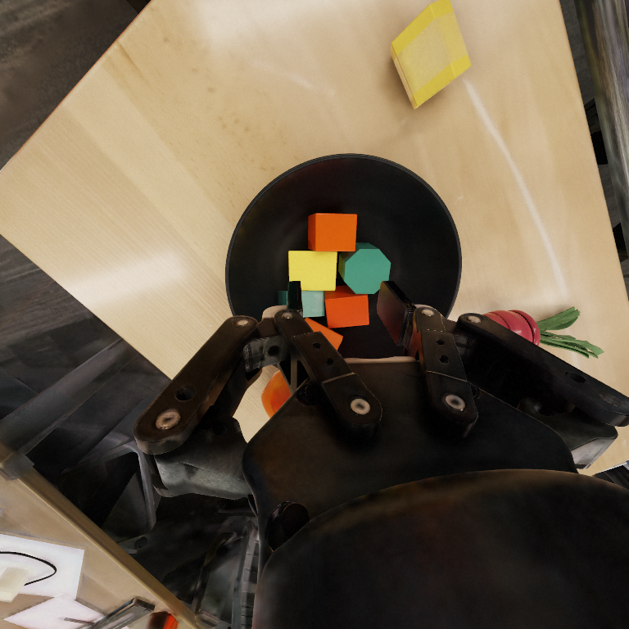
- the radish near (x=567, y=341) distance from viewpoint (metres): 0.265
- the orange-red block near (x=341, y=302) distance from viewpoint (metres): 0.223
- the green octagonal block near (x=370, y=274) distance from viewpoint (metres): 0.215
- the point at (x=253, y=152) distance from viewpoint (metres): 0.213
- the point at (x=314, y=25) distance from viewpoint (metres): 0.185
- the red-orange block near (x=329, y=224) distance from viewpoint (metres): 0.199
